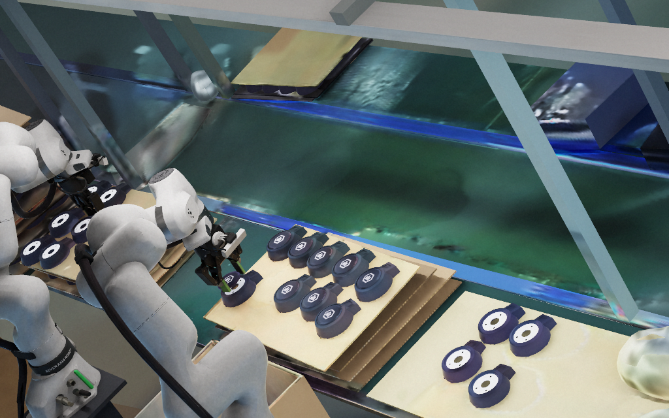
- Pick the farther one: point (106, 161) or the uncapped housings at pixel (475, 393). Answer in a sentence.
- Point (106, 161) is further away.
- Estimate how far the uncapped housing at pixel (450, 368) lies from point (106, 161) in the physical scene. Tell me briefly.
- 5.0 feet
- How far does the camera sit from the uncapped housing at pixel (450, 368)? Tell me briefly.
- Around 12.8 feet.
